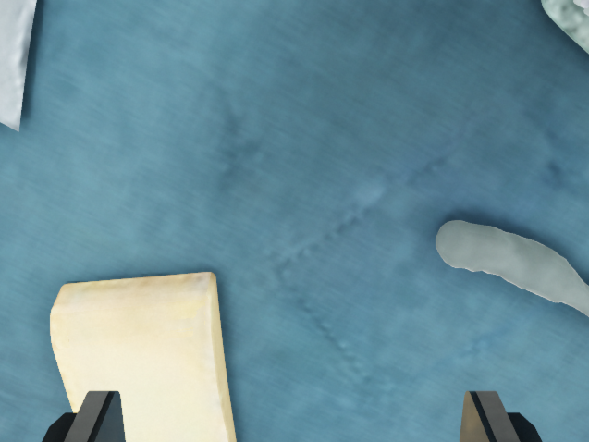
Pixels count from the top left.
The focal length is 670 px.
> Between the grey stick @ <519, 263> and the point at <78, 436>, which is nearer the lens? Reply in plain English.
The point at <78, 436> and the grey stick @ <519, 263> differ in depth, and the closer of them is the point at <78, 436>.
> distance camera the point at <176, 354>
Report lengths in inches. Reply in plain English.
The z-distance from the camera to the point at <176, 354> is 11.2in.
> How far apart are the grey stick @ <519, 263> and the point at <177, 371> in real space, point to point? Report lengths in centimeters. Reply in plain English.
The distance of the grey stick @ <519, 263> from the point at <177, 371> is about 15.0cm.
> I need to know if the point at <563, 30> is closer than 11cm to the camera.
No
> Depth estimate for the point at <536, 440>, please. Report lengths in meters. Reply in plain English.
The point at <536, 440> is at a depth of 0.150m.
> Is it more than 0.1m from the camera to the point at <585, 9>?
Yes
